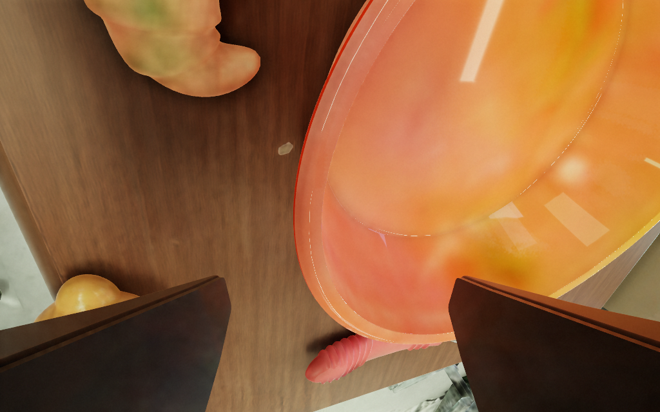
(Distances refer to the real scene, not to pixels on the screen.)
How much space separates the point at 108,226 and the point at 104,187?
0.01 metres

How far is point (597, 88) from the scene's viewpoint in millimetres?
166

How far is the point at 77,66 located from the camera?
0.10 m

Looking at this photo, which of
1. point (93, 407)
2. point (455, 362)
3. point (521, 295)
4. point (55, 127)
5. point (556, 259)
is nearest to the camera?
point (93, 407)

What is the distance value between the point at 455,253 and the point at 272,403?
132 millimetres

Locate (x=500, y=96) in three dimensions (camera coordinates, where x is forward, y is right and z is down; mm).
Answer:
(149, 61, -40)

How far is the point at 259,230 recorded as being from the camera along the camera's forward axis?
0.15 metres

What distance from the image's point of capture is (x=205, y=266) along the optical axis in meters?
0.15

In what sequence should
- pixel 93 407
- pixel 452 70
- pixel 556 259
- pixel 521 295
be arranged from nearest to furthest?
pixel 93 407
pixel 521 295
pixel 452 70
pixel 556 259

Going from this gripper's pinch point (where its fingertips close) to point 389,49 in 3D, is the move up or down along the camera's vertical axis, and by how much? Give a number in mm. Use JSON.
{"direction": "up", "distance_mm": 66}

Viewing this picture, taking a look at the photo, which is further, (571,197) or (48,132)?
(571,197)

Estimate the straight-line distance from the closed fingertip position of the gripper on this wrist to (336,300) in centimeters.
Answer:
2.2

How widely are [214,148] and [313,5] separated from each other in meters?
0.05

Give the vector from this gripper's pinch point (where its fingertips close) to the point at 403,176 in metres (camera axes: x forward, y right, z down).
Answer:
(0.059, 0.025, -0.031)

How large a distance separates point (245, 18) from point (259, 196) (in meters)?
0.06

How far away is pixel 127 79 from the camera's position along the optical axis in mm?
103

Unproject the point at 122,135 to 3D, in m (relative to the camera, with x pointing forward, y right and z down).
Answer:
(0.111, -0.055, -0.019)

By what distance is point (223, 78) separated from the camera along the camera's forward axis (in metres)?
0.10

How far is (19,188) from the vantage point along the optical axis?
0.359ft

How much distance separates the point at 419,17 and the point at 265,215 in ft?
0.26

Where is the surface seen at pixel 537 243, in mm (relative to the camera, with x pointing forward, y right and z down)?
(183, 91, 16)

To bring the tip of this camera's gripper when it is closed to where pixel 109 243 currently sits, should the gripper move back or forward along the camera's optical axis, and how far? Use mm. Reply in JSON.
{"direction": "forward", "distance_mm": 32}

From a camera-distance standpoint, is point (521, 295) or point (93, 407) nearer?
point (93, 407)

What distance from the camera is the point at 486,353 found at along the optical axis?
0.08 metres

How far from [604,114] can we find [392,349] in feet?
0.49

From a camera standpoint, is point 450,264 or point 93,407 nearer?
point 93,407

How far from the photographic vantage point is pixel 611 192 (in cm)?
17.3
